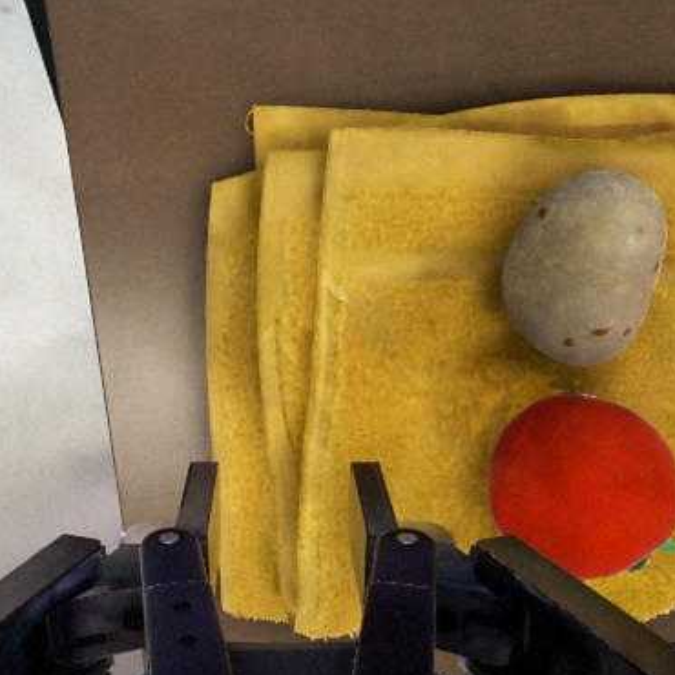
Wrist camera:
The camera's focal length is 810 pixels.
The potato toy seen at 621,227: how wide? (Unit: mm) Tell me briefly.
It's about 38 mm across.
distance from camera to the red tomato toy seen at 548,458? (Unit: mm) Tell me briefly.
Roughly 215 mm.
